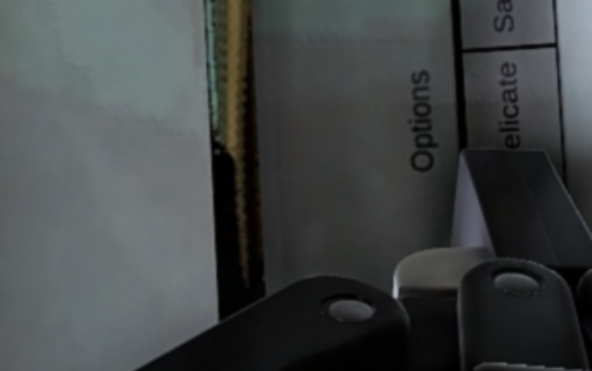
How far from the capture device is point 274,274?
0.583 feet

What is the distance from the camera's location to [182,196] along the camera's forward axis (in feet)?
0.485

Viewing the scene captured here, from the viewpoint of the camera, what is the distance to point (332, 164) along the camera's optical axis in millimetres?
178

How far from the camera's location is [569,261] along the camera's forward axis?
13.6cm

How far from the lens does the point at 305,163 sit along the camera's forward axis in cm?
17.8

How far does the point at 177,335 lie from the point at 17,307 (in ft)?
0.064

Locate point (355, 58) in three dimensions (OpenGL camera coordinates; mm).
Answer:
(9, 19, -178)

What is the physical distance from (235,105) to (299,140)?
0.097ft

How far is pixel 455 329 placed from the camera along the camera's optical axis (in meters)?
0.127

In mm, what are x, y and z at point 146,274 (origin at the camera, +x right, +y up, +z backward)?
(-18, -11, -147)

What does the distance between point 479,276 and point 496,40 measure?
0.060m

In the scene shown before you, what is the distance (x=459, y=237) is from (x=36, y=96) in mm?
61

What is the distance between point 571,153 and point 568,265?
0.042 meters

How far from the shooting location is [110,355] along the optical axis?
146 mm

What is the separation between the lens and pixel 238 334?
11.4 cm

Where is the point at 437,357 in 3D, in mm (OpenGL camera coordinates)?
(14, -17, -122)

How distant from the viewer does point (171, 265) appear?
14.7 centimetres
